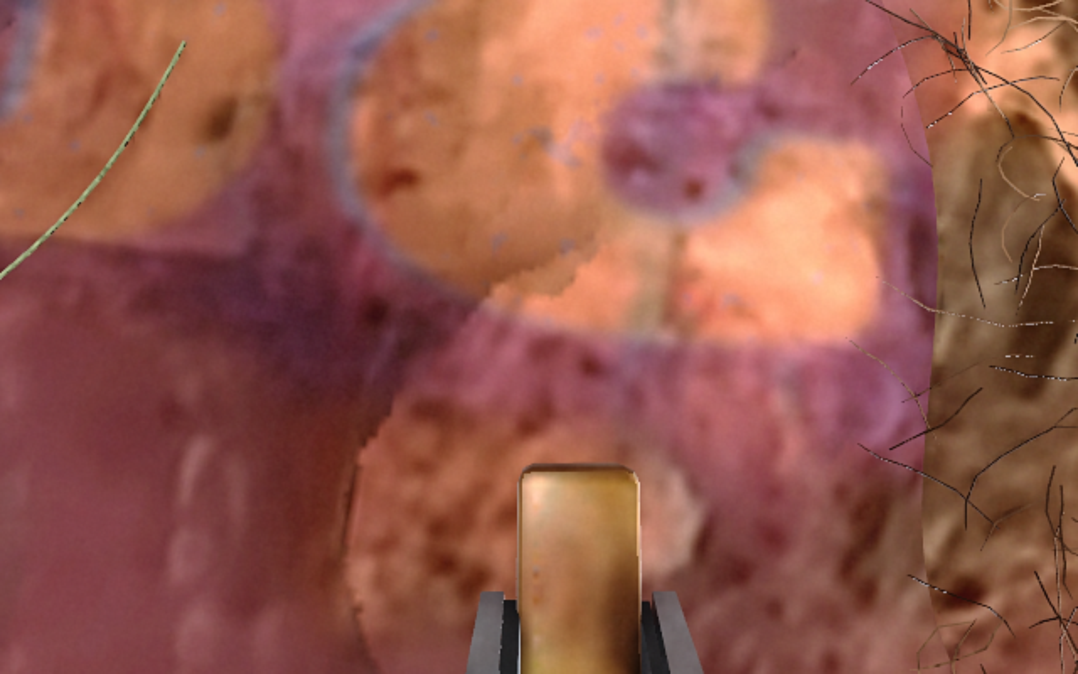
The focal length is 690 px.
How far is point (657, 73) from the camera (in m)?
0.179
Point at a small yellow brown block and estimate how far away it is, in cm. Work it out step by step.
Position in the image: (580, 600)
Edges: (517, 568), (641, 568)
Size in the image = 641 - 517 = 124 px
True size ≈ 2.1 cm
Depth = focal length × true size / size in the image = 690 × 2.1 / 124 = 11.7 cm
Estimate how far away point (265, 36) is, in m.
0.180
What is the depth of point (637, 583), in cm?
11.7
